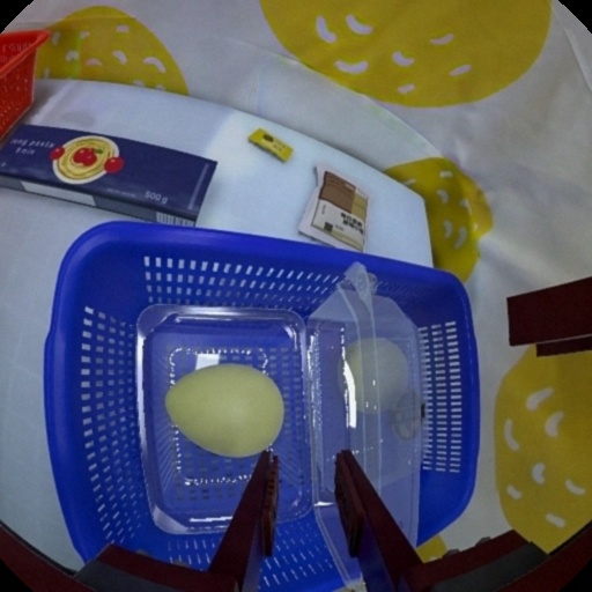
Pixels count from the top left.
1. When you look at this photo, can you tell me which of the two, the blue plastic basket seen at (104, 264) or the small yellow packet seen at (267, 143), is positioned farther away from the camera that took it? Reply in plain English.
Between the small yellow packet seen at (267, 143) and the blue plastic basket seen at (104, 264), the one that lies farther from the camera is the small yellow packet.
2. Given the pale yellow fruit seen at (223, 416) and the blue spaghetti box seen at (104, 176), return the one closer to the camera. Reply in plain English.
The pale yellow fruit seen at (223, 416) and the blue spaghetti box seen at (104, 176) differ in depth, and the closer of them is the pale yellow fruit.
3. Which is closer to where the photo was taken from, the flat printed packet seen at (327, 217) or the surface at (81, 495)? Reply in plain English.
Weighing the flat printed packet seen at (327, 217) against the surface at (81, 495) for camera distance, the nearer is the surface at (81, 495).
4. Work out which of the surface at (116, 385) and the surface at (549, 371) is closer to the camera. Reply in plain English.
Between the surface at (116, 385) and the surface at (549, 371), the lens is nearest to the surface at (116, 385).
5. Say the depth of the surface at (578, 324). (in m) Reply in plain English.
The surface at (578, 324) lies at roughly 0.064 metres from the camera.
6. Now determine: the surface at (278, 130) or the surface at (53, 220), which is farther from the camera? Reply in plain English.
In this photo, of the surface at (278, 130) and the surface at (53, 220), the more distant one is the surface at (278, 130).
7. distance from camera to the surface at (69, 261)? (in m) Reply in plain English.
The camera depth at the surface at (69, 261) is 0.111 metres.
